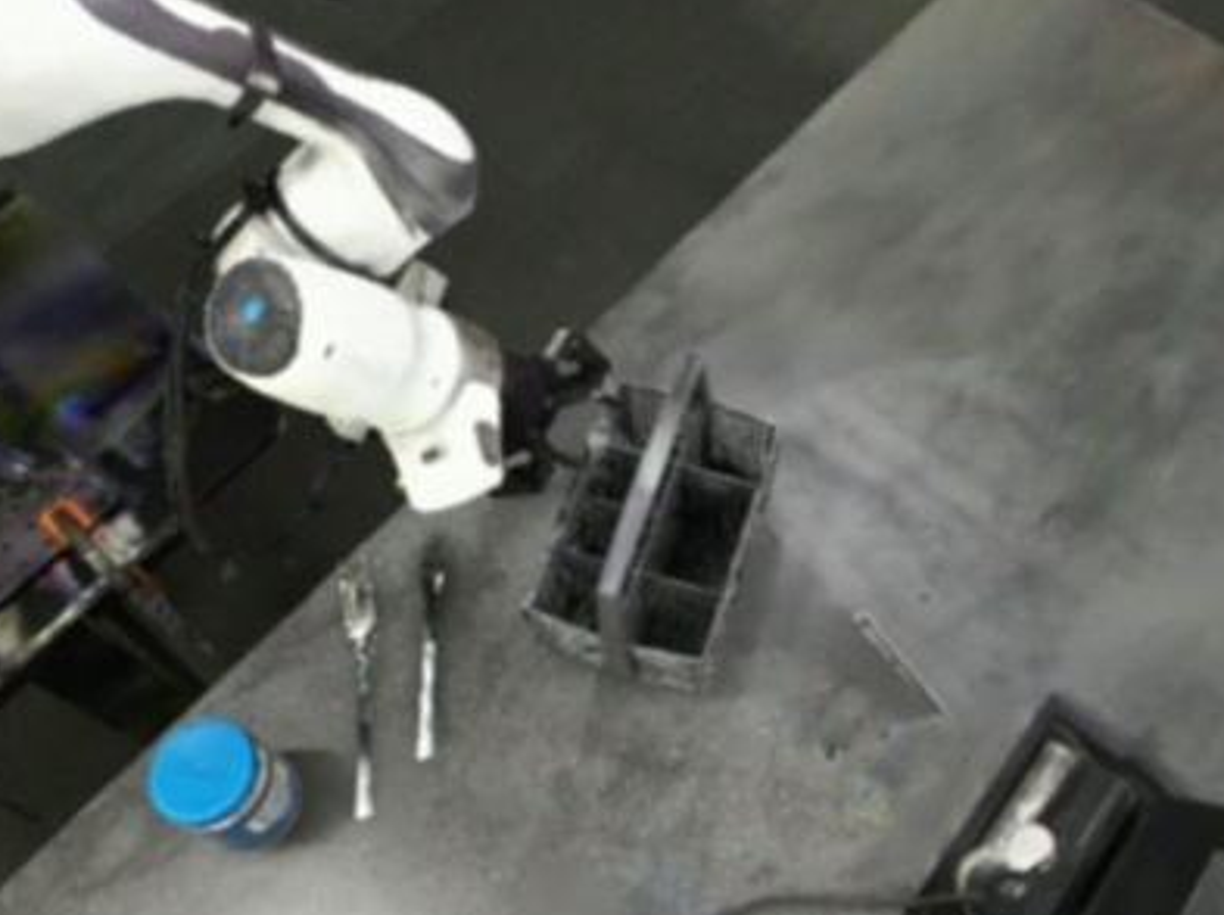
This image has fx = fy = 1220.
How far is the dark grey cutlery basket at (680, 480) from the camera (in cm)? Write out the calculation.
True size ≈ 24.5 cm
Edges: (604, 671), (713, 399)
Size in the image = √((713 - 604)² + (671 - 399)²) = 293 px
Depth = focal length · true size / size in the image = 1220 · 24.5 / 293 = 102.0 cm
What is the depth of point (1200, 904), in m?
0.976
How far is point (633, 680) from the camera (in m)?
1.038
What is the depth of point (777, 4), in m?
2.788
